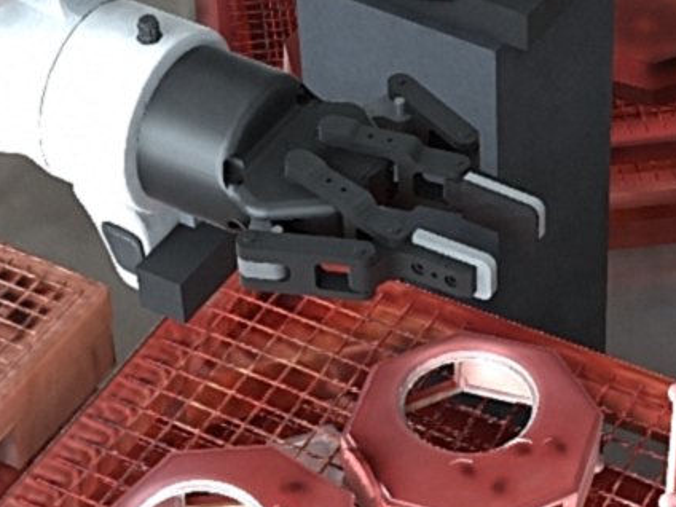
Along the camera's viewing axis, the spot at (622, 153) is 2.3 metres out.
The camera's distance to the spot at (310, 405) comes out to 1.4 metres.
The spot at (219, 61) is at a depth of 1.2 metres.
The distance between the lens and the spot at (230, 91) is 1.1 metres.
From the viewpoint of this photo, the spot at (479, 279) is 1.1 metres away.
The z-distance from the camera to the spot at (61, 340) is 1.4 metres.
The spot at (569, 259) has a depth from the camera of 1.7 metres.
